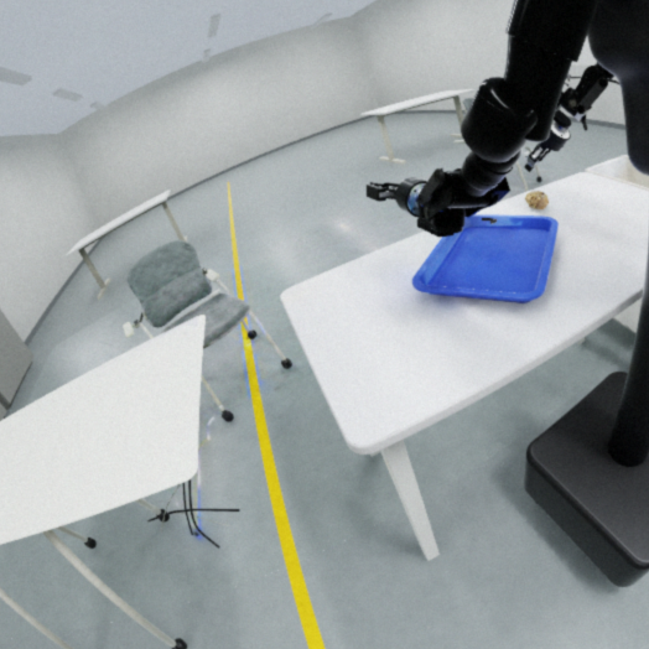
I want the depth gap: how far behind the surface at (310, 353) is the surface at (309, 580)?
28 cm

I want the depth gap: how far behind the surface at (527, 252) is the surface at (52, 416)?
13 cm

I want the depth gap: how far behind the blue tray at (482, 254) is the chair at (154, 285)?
120 cm

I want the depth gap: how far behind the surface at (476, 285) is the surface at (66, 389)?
27 cm

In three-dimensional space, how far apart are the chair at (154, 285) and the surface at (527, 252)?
193 cm

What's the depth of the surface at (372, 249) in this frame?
281 cm

